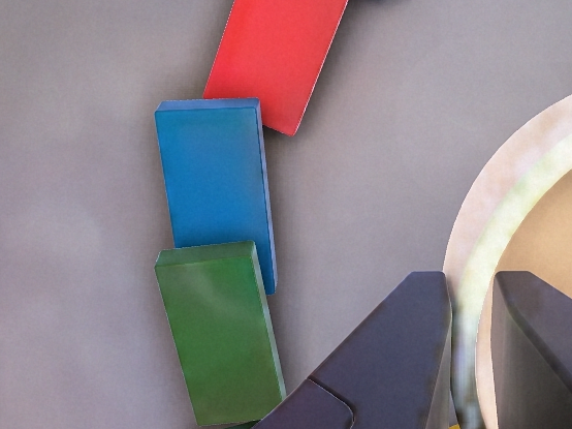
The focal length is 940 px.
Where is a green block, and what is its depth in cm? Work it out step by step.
Pixel: (199, 286)
Opposite edges: (174, 342), (271, 322)
Size in the image = √((271 - 174)² + (342 - 322)²) = 99 px
True size ≈ 2.2 cm
Distance from the camera = focal length · true size / size in the image = 940 · 2.2 / 99 = 20.9 cm
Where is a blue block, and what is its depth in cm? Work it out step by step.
Pixel: (232, 145)
Opposite edges: (168, 202), (269, 192)
Size in the image = √((269 - 168)² + (202 - 192)²) = 101 px
True size ≈ 2.2 cm
Distance from the camera = focal length · true size / size in the image = 940 · 2.2 / 101 = 20.5 cm
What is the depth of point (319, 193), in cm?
21.6
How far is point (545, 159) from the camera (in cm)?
9.4
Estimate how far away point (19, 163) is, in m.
0.213
